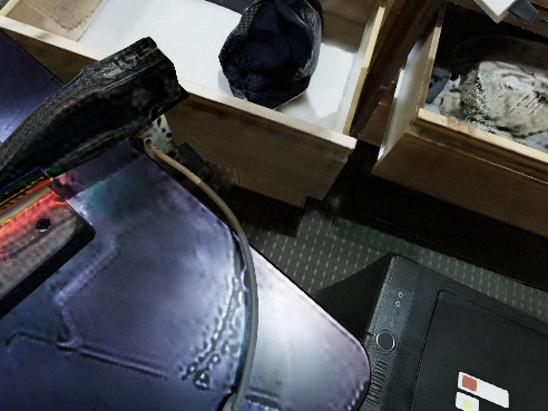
**distance from camera to the dark navy cloth at (x=274, y=72) (m)?**
0.673

**Between the point at (x=480, y=117) and the point at (x=535, y=2), which is further from where the shot was taken?**
point at (x=480, y=117)

**Compute the depth of the point at (x=182, y=335) in camera coordinates. In m, please.**
0.149

**Tell me the distance from the viewpoint to the point at (x=225, y=162). In m, please.**
0.671

